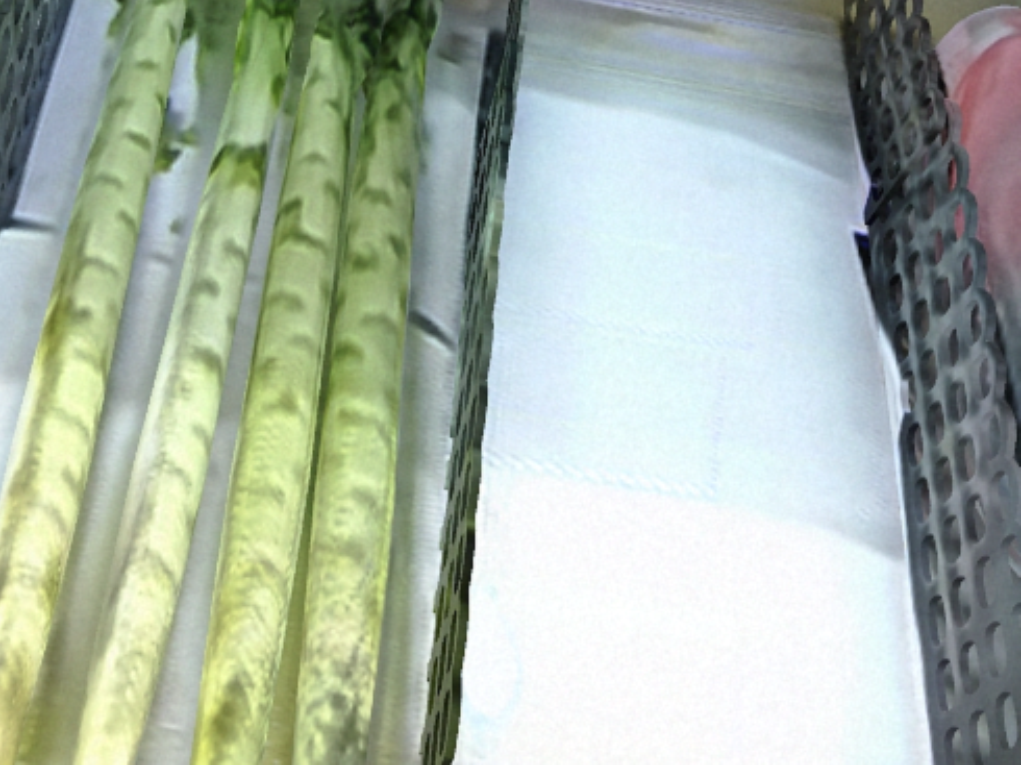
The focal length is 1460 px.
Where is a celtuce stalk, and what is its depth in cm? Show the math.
Position in the image: (67, 388)
Opposite edges: (50, 294), (120, 312)
Apparent size = sqrt((120 - 50)^2 + (312 - 294)^2) = 72 px
Real size ≈ 4.0 cm
Distance = focal length * real size / apparent size = 1460 * 4.0 / 72 = 81.1 cm
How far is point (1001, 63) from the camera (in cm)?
91.1
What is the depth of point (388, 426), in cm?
78.8
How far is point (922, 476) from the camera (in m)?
0.814
